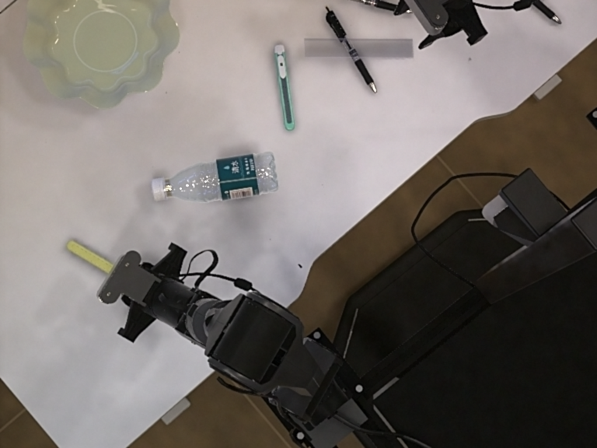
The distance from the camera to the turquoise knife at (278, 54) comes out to 2.0m.
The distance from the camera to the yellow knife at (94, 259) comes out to 1.9m.
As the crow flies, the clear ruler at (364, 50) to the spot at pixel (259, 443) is 1.0m.
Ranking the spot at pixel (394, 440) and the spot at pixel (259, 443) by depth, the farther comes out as the spot at pixel (259, 443).
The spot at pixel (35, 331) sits 1.9m from the camera.
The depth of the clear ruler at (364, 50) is 2.0m.
